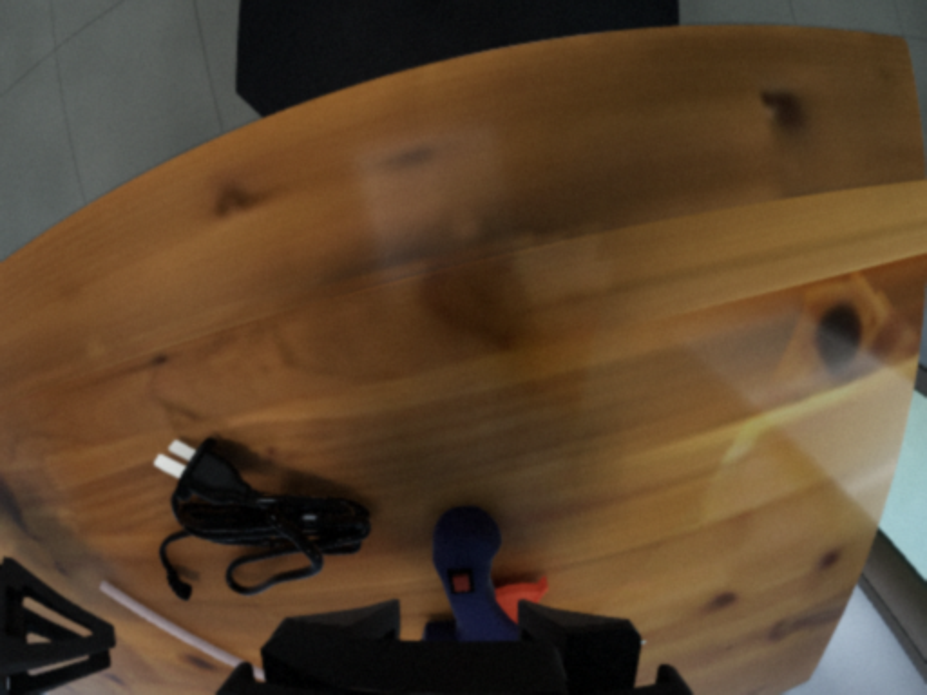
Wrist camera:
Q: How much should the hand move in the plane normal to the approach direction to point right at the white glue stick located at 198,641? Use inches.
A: left by 6.7, then down by 3.2
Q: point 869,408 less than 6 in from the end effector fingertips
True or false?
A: false
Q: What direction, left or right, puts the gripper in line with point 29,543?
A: left
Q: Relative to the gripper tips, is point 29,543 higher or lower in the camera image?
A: higher
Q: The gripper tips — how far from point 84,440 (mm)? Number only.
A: 201
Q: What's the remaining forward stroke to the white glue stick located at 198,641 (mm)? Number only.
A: 71
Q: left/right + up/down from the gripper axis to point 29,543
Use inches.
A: left by 12.1, then down by 1.2
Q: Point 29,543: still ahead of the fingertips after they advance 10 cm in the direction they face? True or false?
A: false
